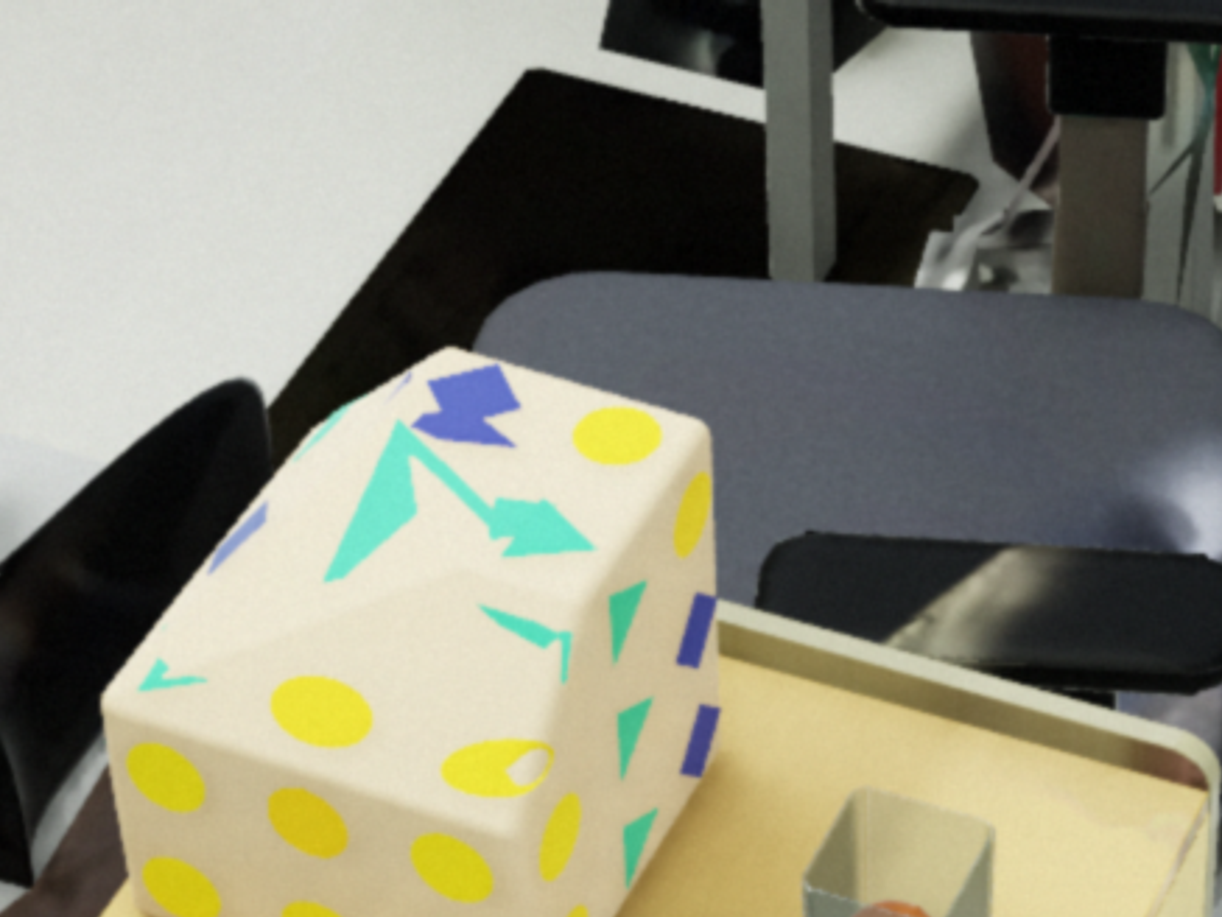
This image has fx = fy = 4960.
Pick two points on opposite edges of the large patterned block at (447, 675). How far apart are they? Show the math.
Physical span ≈ 23.0 cm
Opposite edges: (181, 590), (712, 760)
Apparent span = √((712 − 181)² + (760 − 590)²) = 558 px
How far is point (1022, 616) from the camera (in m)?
2.512
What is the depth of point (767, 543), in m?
2.866
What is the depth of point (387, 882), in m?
1.875
